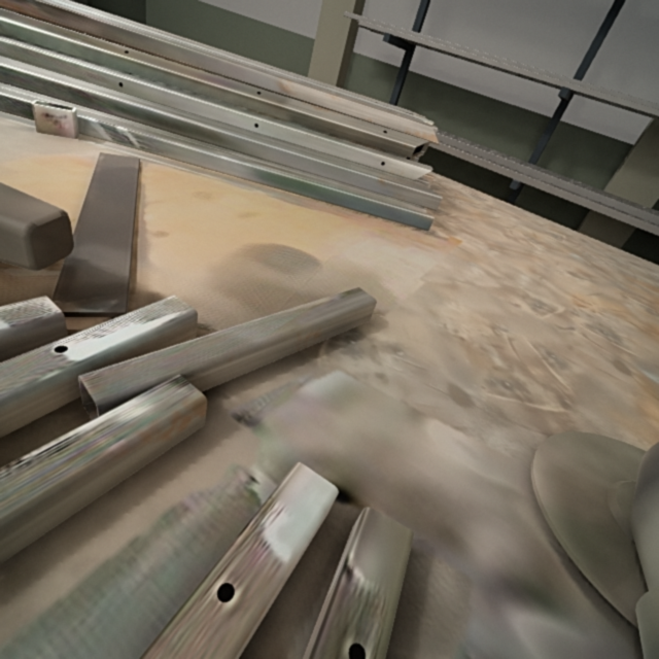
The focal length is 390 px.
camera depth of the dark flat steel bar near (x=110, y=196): 10 inches
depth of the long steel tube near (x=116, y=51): 14 inches
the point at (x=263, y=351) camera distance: 6 inches
